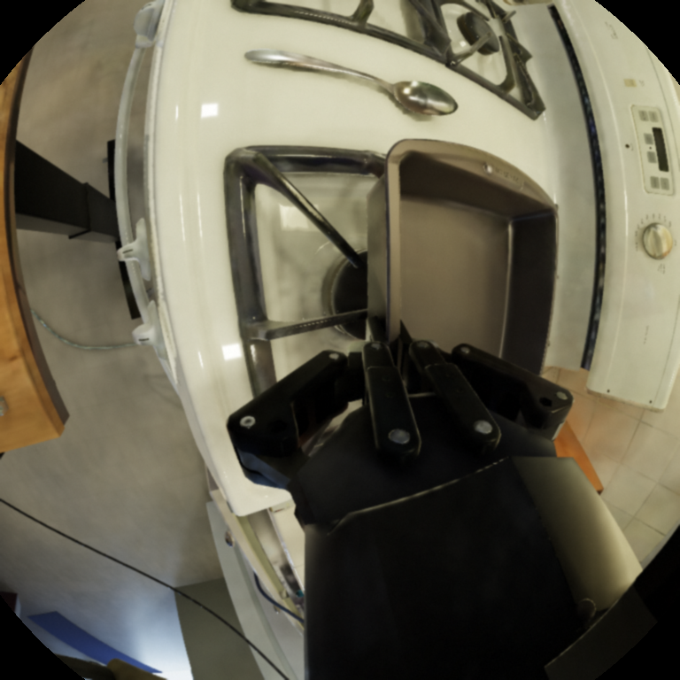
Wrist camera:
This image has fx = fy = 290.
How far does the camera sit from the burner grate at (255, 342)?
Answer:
200mm.
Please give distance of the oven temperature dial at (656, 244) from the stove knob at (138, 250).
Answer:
599mm.
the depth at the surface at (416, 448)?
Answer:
70mm.
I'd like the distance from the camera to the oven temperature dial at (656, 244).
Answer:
218mm.
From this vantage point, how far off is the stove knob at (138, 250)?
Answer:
180mm.
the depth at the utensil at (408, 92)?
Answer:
201mm.
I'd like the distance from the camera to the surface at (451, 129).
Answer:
238mm.
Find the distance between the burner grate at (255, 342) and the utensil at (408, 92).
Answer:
265mm.
